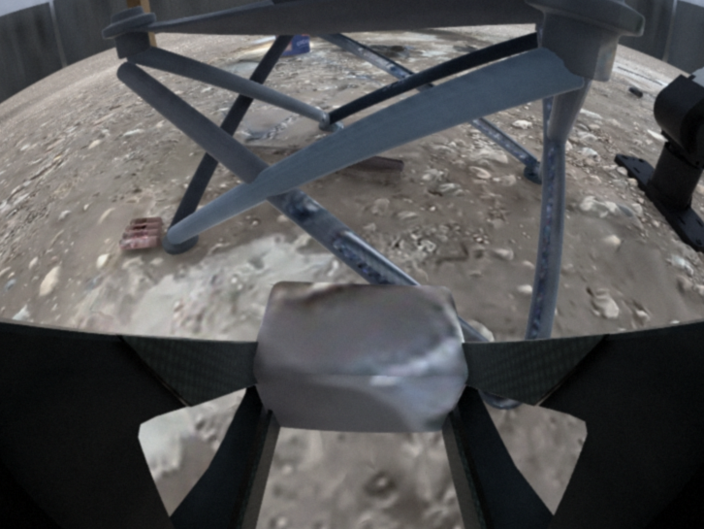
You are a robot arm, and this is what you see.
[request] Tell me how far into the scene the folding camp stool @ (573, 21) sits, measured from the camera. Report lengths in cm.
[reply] 6.3 centimeters.
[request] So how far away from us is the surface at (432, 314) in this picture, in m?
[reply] 0.074 meters.
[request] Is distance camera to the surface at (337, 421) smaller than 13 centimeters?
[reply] Yes.
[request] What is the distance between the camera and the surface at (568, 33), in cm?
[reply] 6.6 centimeters.
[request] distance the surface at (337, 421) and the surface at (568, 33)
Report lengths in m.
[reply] 0.117 meters.
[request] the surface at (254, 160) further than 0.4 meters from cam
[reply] No.
